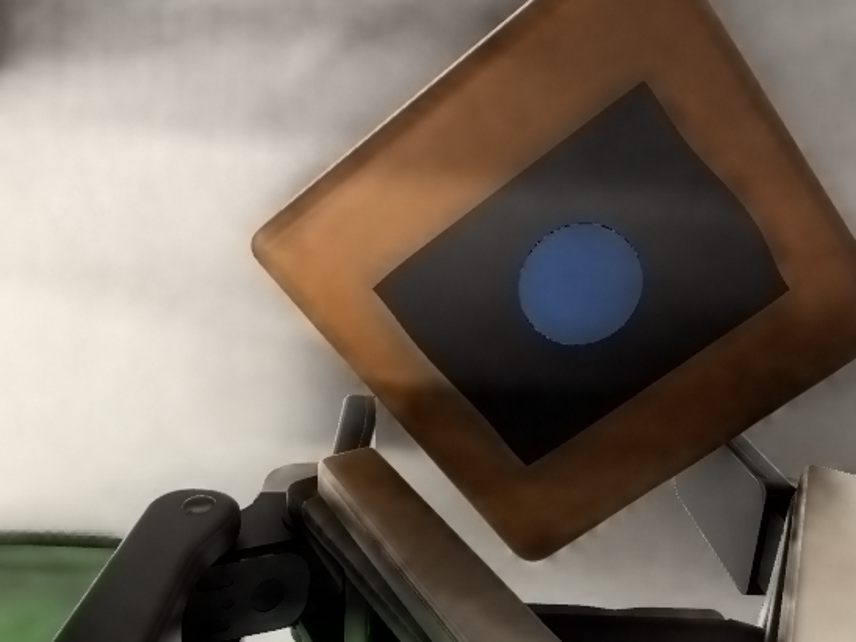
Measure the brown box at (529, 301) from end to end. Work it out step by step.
Real size ~ 8.5 cm
Edges: (387, 408), (779, 114)
Size in the image = sqrt((779 - 387)**2 + (408 - 114)**2) = 490 px
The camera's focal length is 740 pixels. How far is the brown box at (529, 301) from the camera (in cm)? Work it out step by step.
Depth = focal length * real size / size in the image = 740 * 8.5 / 490 = 12.8 cm
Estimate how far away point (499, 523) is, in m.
0.148
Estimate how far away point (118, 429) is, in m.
0.187
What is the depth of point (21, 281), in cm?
17.5
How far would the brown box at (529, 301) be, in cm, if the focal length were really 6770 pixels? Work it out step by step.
Depth = focal length * real size / size in the image = 6770 * 8.5 / 490 = 117.4 cm
